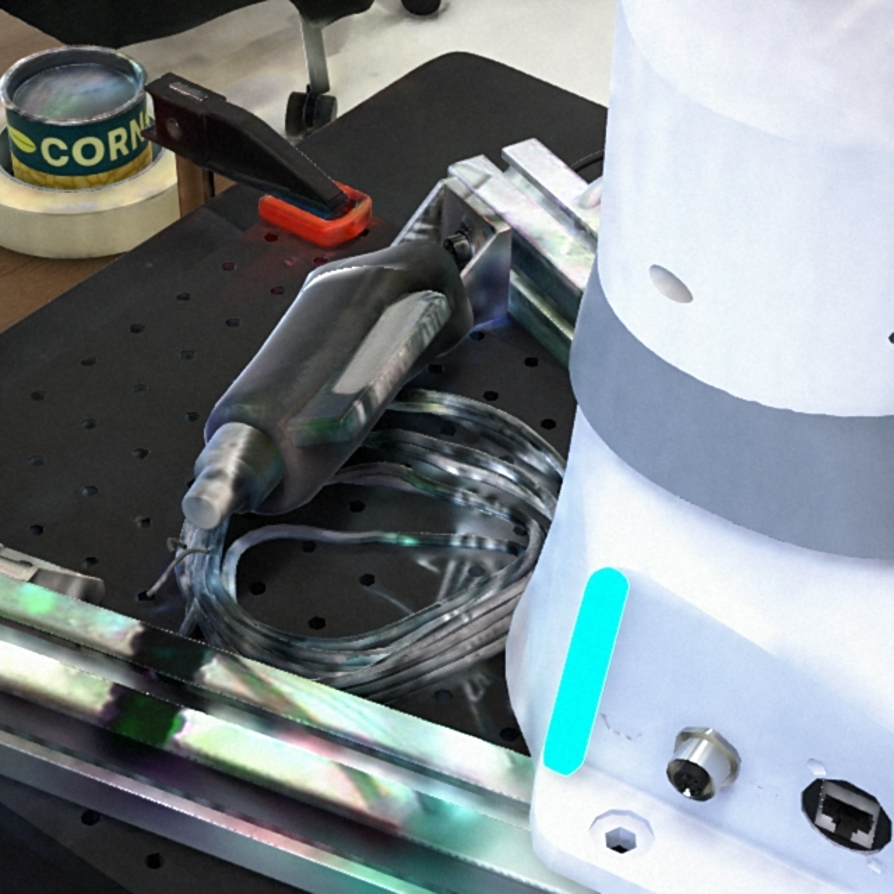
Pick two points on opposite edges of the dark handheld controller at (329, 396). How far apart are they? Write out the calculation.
Physical size: about 4.5 cm
Opposite edges: (268, 338), (368, 433)
Size in the image = sqrt((368 - 268)^2 + (433 - 338)^2) = 138 px
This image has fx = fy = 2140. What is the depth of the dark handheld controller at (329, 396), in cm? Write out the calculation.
Depth = focal length * physical size / size in the image = 2140 * 4.5 / 138 = 69.8 cm
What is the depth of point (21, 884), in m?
0.610
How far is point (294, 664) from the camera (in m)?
0.646
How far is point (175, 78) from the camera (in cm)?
86.0
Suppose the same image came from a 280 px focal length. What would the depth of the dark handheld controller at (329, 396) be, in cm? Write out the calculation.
Depth = focal length * physical size / size in the image = 280 * 4.5 / 138 = 9.1 cm
